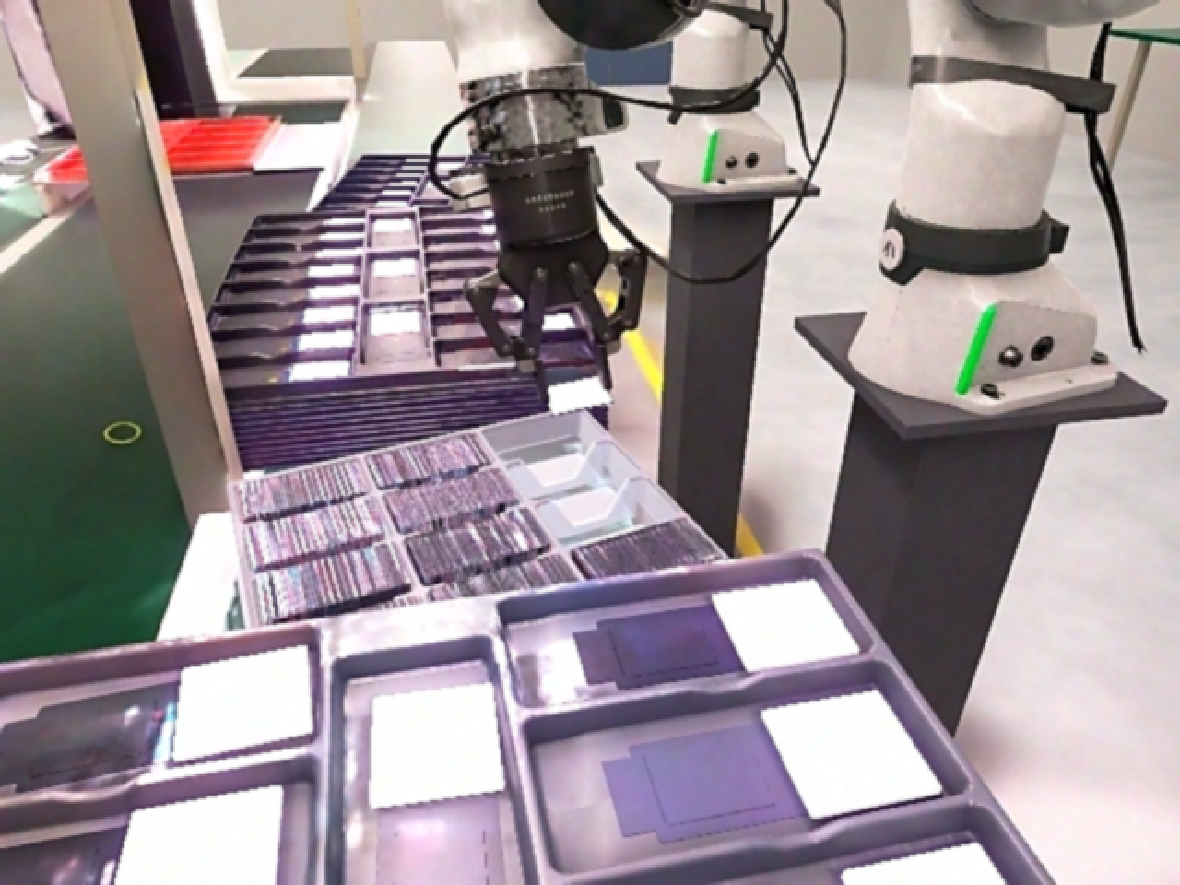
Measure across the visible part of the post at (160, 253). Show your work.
Physical size ≈ 5.0 cm
Opposite edges: (114, 267), (187, 246)
Size in pixels = sqrt((187 - 114)^2 + (267 - 246)^2) = 76 px
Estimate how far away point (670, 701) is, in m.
0.315
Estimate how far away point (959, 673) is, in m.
0.914
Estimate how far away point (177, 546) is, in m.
0.676
